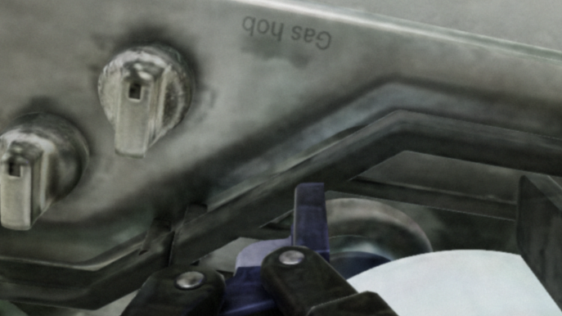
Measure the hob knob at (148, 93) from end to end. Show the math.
Real size ≈ 4.8 cm
Endpoints: (133, 41), (161, 137)
Apparent size = √((161 − 133)² + (137 − 41)²) = 100 px
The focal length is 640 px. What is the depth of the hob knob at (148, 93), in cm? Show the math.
Depth = focal length × real size / apparent size = 640 × 4.8 / 100 = 30.7 cm
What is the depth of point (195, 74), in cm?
32.2
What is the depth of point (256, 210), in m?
0.316
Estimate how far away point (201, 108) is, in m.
0.331
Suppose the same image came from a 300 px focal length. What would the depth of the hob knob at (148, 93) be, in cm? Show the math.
Depth = focal length × real size / apparent size = 300 × 4.8 / 100 = 14.4 cm
